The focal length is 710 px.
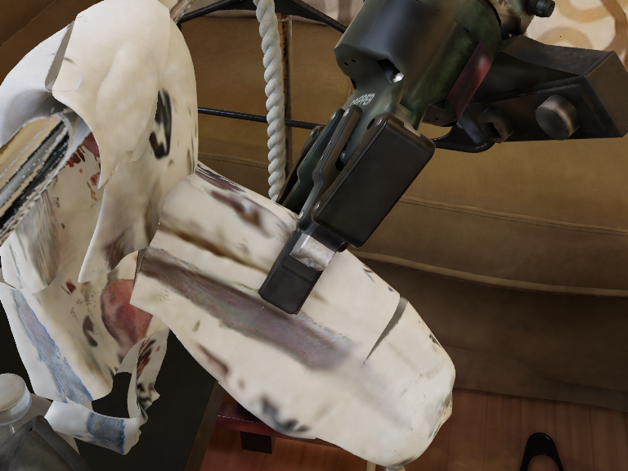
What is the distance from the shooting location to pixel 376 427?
0.377 m

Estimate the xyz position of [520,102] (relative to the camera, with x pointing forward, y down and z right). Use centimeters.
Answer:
(39.0, -7.3, 11.4)

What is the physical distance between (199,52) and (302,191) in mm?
915

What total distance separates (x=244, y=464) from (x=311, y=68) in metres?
0.643

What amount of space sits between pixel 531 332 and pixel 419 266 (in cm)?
24.1

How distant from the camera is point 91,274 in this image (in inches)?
12.55

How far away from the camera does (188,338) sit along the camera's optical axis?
336 millimetres

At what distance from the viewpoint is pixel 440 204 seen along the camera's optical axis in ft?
3.032

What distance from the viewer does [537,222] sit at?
35.87 inches

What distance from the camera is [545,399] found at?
1220mm

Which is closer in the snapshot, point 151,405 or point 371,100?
point 371,100

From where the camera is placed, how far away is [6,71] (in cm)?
113.0

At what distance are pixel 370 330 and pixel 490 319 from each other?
2.519 feet

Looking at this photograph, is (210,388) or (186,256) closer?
(186,256)

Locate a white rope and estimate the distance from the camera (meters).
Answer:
[271, 33], 0.458 meters

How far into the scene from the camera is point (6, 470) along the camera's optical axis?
0.323 m

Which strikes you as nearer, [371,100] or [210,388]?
[371,100]

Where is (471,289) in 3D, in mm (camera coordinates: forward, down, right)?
(1055, 80, 235)
